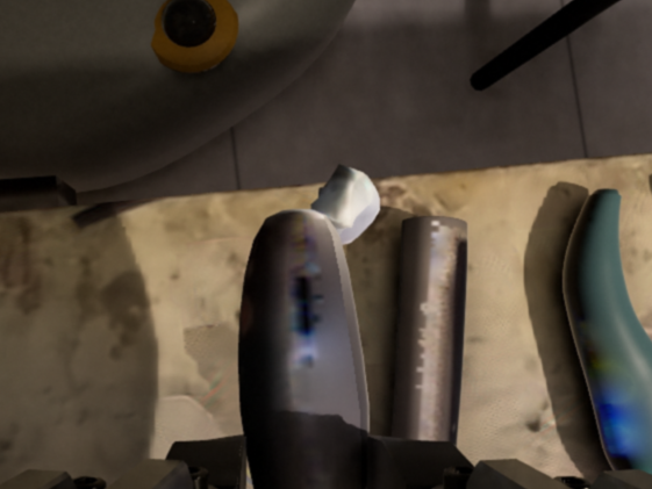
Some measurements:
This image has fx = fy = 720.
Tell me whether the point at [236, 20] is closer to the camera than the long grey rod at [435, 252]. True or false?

False.

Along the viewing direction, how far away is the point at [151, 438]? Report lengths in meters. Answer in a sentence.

That's 0.196 m.

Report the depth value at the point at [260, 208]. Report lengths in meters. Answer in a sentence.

It's about 0.205 m away.

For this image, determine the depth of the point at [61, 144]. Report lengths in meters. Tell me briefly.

Close to 0.575 m.

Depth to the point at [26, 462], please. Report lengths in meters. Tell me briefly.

0.191 m from the camera.

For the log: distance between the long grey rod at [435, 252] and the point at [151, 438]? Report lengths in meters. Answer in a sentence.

My estimate is 0.093 m.

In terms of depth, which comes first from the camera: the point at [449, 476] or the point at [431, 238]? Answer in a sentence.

The point at [449, 476] is closer.

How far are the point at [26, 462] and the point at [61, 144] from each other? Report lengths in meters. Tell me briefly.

About 0.431 m apart.

